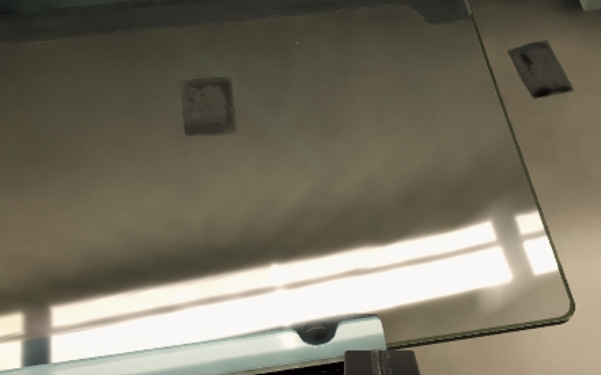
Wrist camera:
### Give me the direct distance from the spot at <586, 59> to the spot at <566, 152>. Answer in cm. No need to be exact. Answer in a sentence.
It's about 5 cm.

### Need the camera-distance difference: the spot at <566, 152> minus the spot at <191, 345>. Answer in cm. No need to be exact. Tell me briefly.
About 9 cm further away.

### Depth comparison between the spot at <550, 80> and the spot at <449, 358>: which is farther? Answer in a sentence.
The spot at <550, 80> is further away.

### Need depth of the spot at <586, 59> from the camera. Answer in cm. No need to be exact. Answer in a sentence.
That's 32 cm.

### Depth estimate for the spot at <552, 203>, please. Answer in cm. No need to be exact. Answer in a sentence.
The depth is 29 cm.

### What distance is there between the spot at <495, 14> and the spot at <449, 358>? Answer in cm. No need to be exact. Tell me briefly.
About 16 cm.

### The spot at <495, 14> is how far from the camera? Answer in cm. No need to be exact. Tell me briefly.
About 34 cm from the camera.

